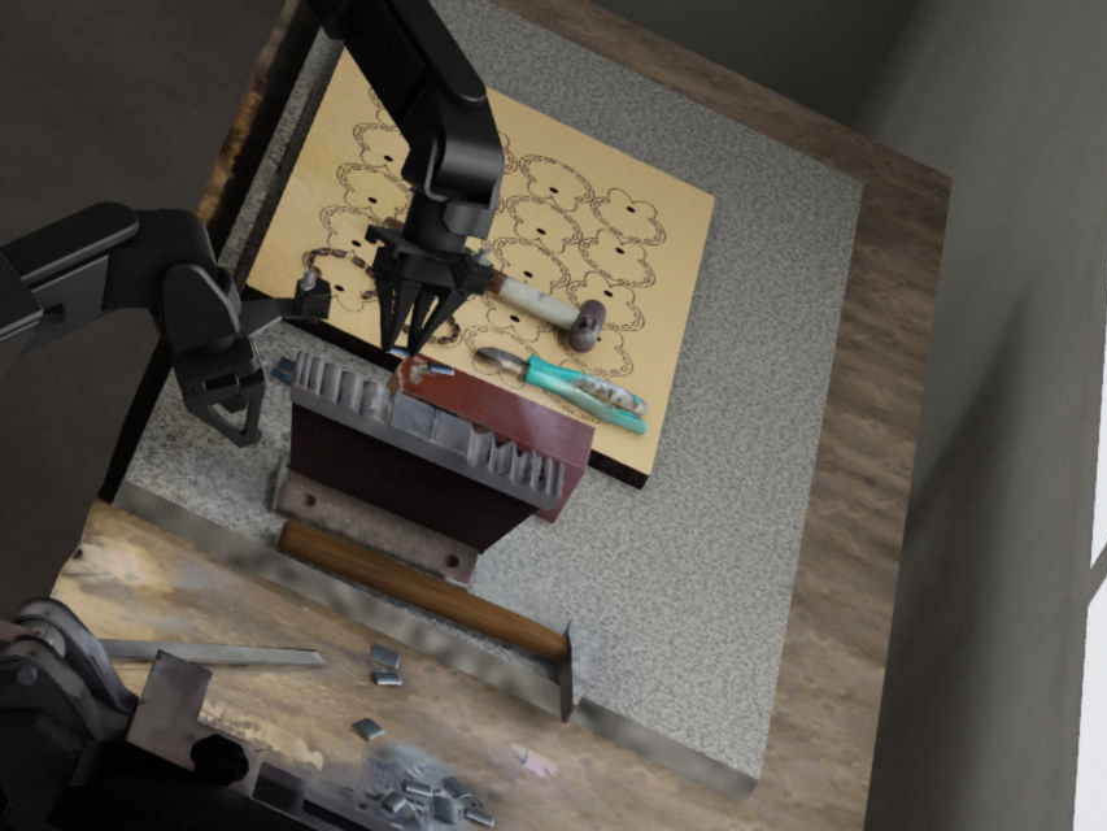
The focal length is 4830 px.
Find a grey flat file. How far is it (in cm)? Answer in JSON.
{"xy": [206, 649], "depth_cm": 396.4}
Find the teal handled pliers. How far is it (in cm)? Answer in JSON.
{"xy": [556, 379], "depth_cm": 447.1}
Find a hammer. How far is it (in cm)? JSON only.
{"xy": [466, 613], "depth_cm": 410.7}
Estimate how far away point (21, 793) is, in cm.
361.2
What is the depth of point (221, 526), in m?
4.084
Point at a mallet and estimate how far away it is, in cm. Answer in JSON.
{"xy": [535, 301], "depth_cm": 456.9}
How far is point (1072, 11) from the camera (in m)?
5.896
